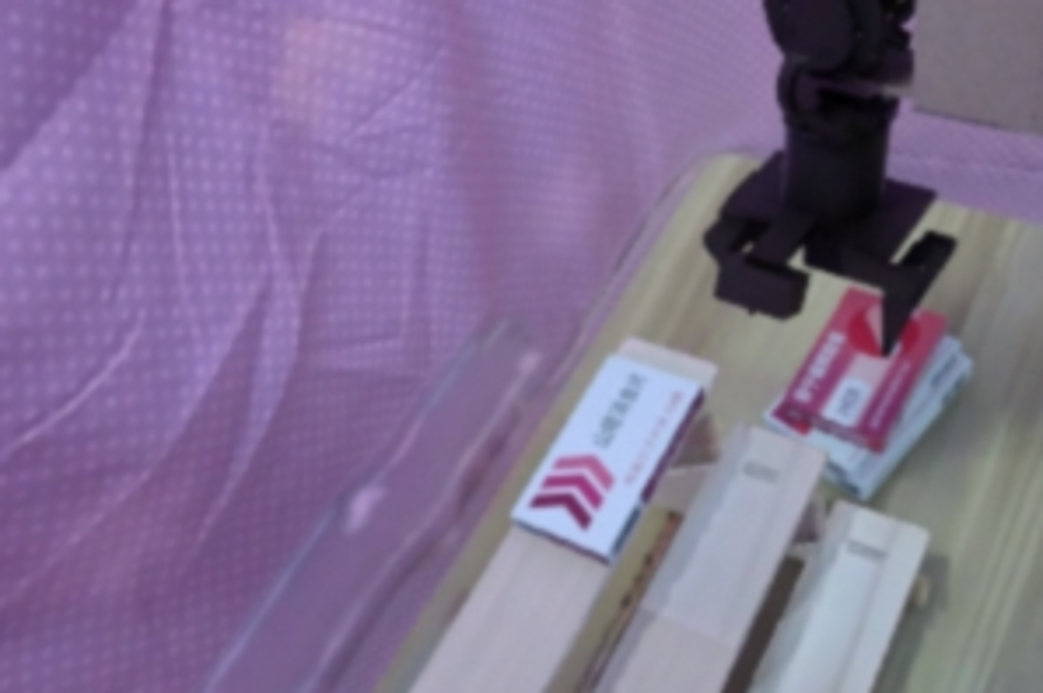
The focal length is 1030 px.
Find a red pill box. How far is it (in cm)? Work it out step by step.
Pixel: (869, 400)
Edge pixels: (815, 340), (913, 392)
Size in the image = sqrt((913 - 815)^2 + (392 - 340)^2) = 111 px
Physical size ≈ 7.9 cm
Depth = focal length * physical size / size in the image = 1030 * 7.9 / 111 = 73.3 cm
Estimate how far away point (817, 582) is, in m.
0.664
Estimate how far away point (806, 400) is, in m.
0.716
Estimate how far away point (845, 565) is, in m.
0.667
